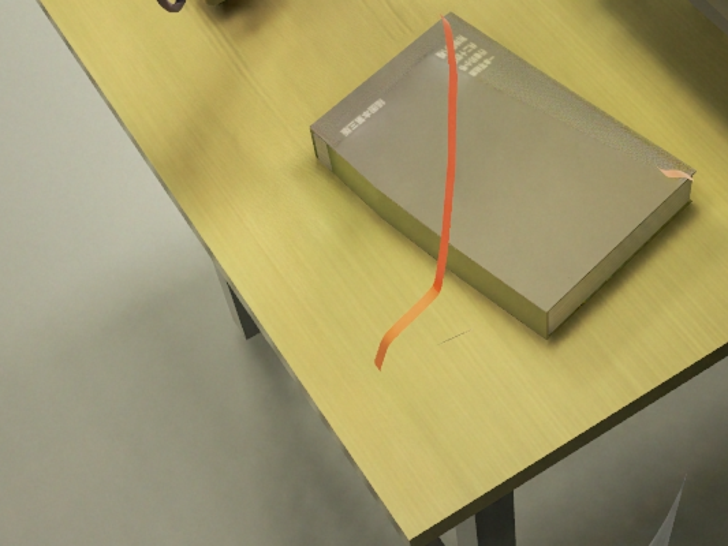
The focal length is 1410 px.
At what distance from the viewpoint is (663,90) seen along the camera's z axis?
3.920 feet

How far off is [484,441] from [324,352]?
14.5 centimetres

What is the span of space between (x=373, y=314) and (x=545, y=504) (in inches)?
30.82

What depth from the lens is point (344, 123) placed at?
1159mm

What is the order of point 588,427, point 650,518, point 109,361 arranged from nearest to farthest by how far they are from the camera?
point 588,427, point 650,518, point 109,361

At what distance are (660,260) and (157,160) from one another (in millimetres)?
431

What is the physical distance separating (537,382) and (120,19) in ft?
1.774

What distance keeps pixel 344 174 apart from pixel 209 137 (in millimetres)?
137

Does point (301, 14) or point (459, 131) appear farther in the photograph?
point (301, 14)

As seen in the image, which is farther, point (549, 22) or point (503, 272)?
point (549, 22)

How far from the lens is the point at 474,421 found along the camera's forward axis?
104.1 cm

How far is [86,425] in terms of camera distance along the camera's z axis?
194.2cm

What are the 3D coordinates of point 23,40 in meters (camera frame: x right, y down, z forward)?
(-0.568, -0.389, 2.367)

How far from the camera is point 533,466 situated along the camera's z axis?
3.350 ft

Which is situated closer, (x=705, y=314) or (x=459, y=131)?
(x=705, y=314)

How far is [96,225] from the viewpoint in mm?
2133

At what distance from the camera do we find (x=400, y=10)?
4.198 feet

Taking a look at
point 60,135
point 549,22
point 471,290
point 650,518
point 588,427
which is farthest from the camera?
point 60,135

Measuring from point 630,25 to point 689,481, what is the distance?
76.2 centimetres

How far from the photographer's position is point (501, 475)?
3.327 ft

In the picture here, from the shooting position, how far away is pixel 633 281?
43.02 inches

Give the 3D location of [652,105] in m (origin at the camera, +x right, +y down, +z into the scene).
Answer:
(0.242, -0.141, 1.187)

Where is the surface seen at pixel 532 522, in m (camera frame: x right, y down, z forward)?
(0.213, 0.316, 1.793)
